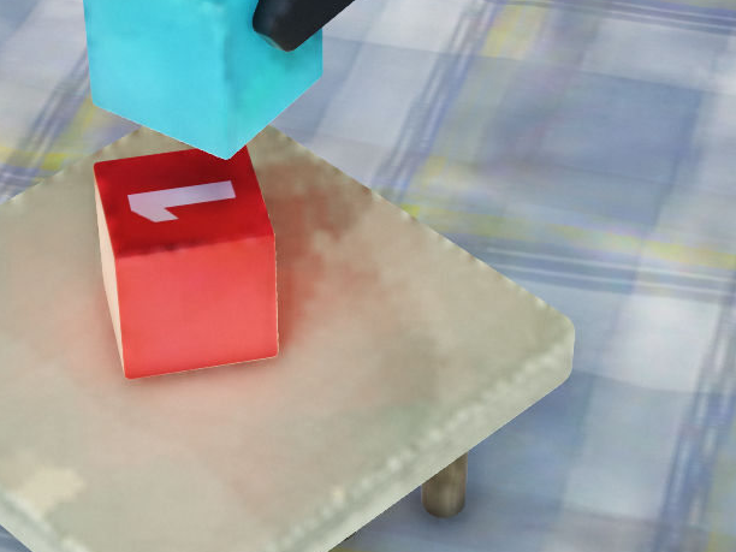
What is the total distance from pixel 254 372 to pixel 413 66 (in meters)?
0.177

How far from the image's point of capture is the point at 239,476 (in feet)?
1.354

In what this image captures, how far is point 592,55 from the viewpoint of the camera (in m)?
0.595

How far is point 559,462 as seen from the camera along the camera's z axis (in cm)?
48.3

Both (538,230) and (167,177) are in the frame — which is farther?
(538,230)

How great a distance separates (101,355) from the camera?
0.437 m

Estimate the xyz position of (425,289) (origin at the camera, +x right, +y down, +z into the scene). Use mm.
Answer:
(11, 3, 452)

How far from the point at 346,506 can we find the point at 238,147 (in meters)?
0.072

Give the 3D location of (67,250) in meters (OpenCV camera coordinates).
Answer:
(-0.060, -0.005, 0.460)

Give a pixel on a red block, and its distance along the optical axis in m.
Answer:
[218, 267], 0.418 m

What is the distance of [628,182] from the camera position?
0.555 metres

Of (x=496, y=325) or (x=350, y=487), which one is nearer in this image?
(x=350, y=487)

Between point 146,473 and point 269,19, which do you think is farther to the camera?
point 146,473

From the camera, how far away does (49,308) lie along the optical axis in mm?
447

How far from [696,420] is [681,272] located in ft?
0.150

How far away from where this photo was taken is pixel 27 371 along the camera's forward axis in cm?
43.3

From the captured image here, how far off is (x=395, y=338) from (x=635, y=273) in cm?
10.4

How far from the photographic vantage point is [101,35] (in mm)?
379
